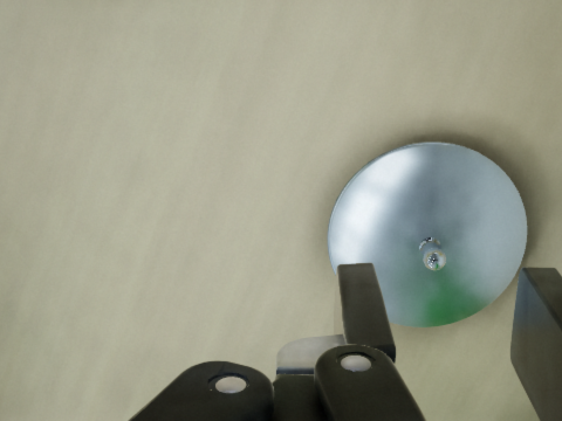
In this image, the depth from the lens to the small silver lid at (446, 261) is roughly 21 cm.
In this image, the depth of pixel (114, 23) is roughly 21 cm.
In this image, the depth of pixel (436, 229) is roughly 21 cm.
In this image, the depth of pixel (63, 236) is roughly 23 cm.
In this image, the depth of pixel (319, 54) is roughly 21 cm.
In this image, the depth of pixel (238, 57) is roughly 21 cm.
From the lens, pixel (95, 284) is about 23 cm away.
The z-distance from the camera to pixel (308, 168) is 22 cm.
